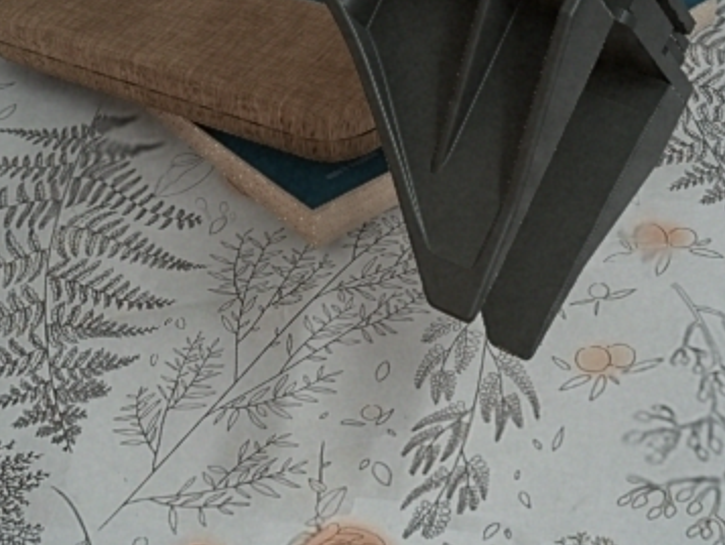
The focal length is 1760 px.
[request] How far away from the viewer does the brown elongated case located at x=260, y=37 sit?
[reply] 59.7 cm
[request] is the camera less than 20 cm away from the point at x=124, y=527
Reply YES or NO.
[reply] NO
[request] Report the depth value at the point at x=126, y=468.
[reply] 50.7 cm
[request] Which is closer: the point at x=187, y=480, the point at x=453, y=289?
[reply] the point at x=453, y=289
[request] Work out how far the point at x=616, y=37 is from the camera's viewpoint.
[reply] 42.8 cm
[request] Tell me the distance from the viewpoint to the point at x=598, y=375.
[reply] 52.1 cm
[request] How far does the point at x=275, y=269 sit from the brown elongated case located at x=260, y=37?
[reply] 8.5 cm
